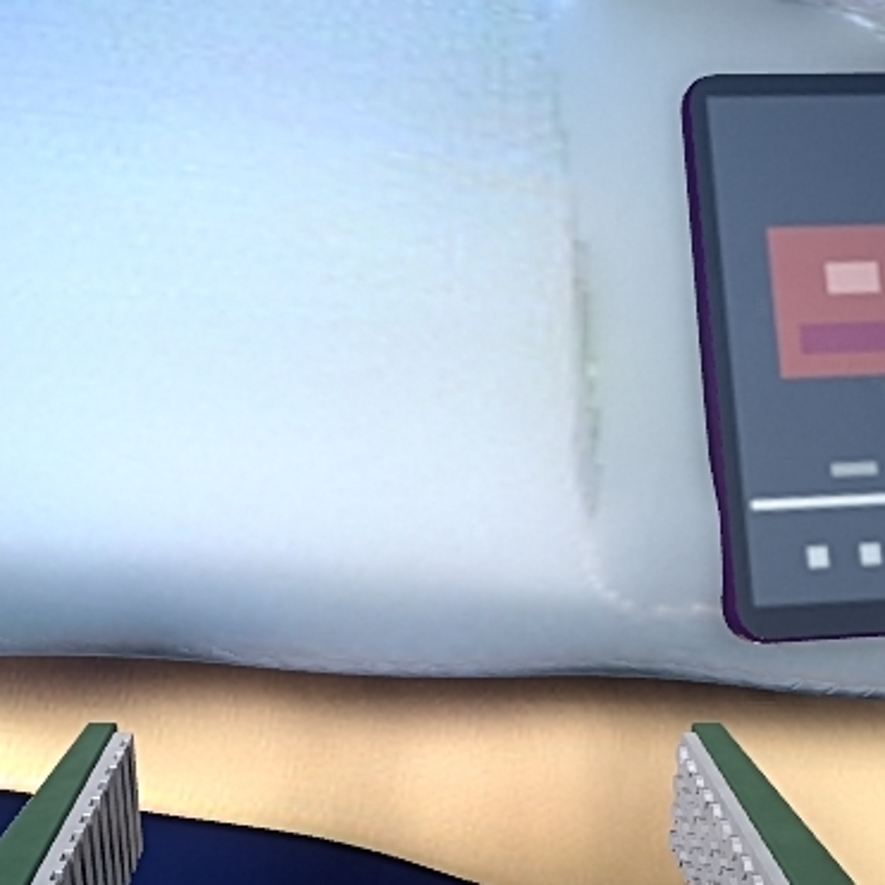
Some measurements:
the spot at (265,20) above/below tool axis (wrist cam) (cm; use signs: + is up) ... +14.2
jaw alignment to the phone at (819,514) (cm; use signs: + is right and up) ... [+10.7, +1.9]
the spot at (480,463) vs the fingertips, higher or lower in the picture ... higher
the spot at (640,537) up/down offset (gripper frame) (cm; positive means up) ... +1.3
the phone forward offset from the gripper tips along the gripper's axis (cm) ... 8.5
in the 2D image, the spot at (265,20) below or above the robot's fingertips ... above
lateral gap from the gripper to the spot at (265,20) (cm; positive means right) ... -3.5
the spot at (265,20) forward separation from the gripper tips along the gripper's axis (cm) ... 13.4
